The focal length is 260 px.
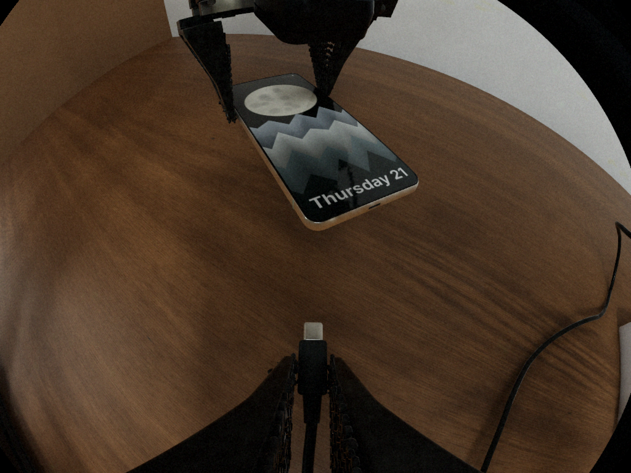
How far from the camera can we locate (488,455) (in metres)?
0.087

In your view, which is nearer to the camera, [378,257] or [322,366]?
[322,366]

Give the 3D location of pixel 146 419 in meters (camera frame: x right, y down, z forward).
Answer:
(-0.105, 0.114, 0.110)

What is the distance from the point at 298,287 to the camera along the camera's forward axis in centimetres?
16.2

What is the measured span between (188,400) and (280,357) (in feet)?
0.209

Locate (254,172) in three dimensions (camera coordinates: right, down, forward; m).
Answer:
(-0.053, -0.056, 0.217)

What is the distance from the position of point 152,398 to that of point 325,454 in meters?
0.109

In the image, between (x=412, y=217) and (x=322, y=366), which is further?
(x=412, y=217)

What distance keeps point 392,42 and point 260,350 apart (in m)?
0.515

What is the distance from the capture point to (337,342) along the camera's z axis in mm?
143

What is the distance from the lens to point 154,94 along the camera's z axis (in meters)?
0.326

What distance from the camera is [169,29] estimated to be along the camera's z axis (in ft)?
1.866

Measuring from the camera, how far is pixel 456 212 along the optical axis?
195 millimetres

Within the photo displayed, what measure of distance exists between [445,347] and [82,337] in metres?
0.259

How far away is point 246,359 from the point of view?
0.137m

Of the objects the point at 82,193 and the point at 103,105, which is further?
the point at 103,105

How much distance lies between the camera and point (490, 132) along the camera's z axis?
0.269 m
